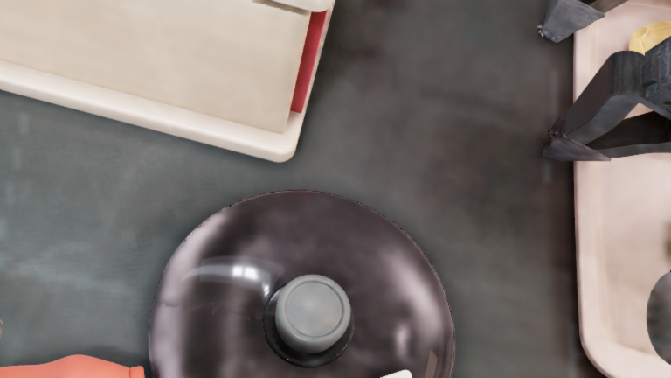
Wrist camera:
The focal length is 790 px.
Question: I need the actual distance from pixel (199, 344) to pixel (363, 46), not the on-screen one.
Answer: roughly 6.3 inches

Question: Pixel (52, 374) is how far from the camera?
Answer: roughly 10.0 inches

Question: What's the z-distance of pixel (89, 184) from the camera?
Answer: roughly 12.3 inches

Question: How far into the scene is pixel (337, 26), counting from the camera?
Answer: roughly 14.5 inches

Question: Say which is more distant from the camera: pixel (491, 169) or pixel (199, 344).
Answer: pixel (491, 169)

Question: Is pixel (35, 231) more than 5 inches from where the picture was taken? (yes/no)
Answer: yes

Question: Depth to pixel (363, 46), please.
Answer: roughly 14.4 inches

